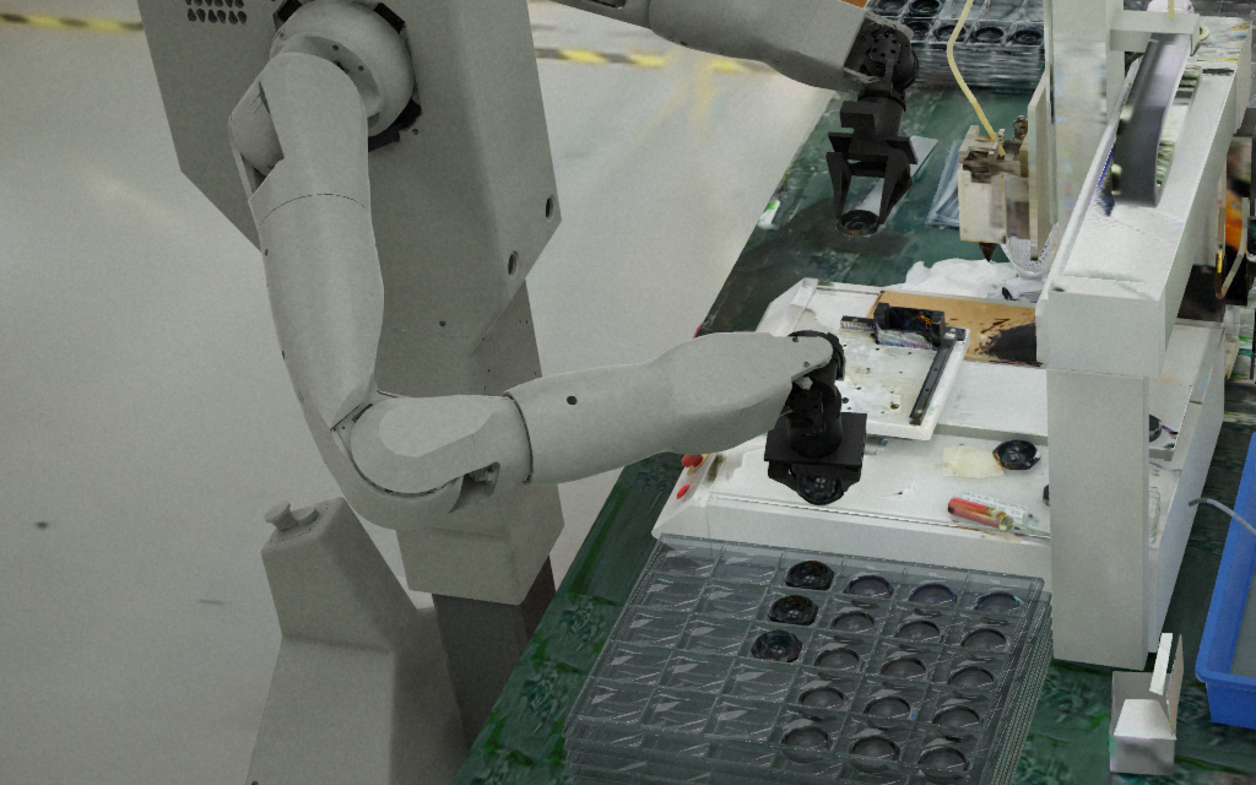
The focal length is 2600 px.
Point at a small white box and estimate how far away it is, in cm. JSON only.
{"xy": [1146, 732], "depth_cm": 266.2}
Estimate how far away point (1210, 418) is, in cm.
302.5
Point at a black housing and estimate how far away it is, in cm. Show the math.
Location: (786, 648)
Edge pixels: (754, 642), (801, 648)
Apparent size = √((801 − 754)² + (648 − 642)²) = 47 px
Actual size ≈ 5.2 cm
Depth = focal length × actual size / apparent size = 2600 × 5.2 / 47 = 287.7 cm
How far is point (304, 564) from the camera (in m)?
3.357
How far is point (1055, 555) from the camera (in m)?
2.743
